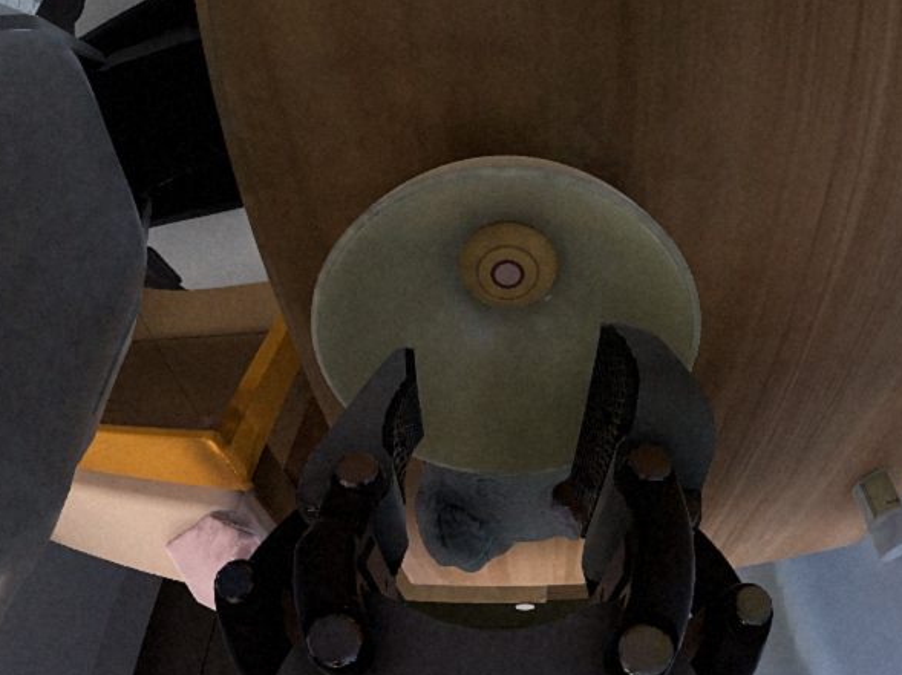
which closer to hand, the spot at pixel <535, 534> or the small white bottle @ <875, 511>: spot at pixel <535, 534>
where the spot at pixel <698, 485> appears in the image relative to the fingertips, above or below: below
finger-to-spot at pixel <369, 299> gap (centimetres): 5.6
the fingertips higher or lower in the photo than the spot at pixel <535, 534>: higher
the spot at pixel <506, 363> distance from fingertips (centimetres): 6.1
